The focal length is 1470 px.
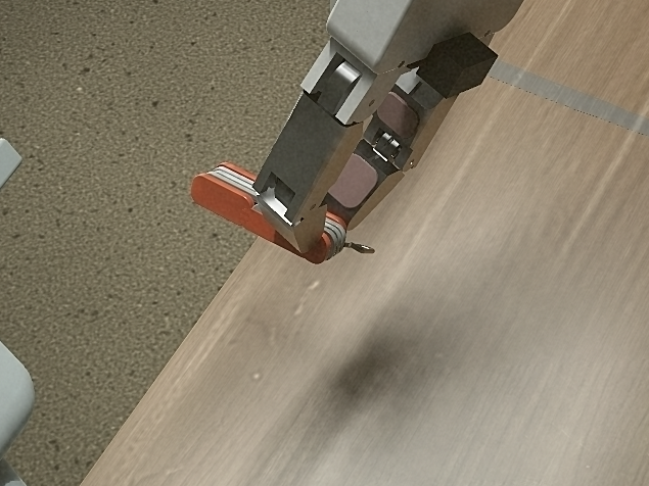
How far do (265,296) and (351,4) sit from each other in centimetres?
37.5

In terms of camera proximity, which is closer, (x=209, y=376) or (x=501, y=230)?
(x=209, y=376)

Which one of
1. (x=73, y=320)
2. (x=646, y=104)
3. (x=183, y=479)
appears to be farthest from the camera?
(x=73, y=320)

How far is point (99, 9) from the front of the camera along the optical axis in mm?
2604

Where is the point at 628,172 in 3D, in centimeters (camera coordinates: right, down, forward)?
(24.5, -5.7, 118.4)

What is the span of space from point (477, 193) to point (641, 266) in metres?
0.142

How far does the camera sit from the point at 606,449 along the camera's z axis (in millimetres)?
1034

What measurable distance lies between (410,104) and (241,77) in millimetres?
1604

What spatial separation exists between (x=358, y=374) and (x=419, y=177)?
193mm

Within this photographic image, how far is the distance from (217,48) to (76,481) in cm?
85.0

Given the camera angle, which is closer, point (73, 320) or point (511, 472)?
point (511, 472)

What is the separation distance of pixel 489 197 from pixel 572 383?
180mm

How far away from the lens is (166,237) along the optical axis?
230.1cm

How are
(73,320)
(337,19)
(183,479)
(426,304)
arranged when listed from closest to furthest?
(337,19), (183,479), (426,304), (73,320)

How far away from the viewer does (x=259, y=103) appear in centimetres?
246.6

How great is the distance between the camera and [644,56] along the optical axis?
4.133ft

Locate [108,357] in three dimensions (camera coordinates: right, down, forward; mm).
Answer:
(-319, 170, 2169)

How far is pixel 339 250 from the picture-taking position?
37.28 inches

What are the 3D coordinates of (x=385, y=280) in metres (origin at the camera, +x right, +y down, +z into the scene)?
(0.047, 0.029, 1.123)

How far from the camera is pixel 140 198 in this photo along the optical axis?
234.8cm

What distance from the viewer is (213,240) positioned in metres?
2.296

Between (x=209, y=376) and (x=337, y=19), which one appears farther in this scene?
(x=209, y=376)

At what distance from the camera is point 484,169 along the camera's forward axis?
46.73 inches
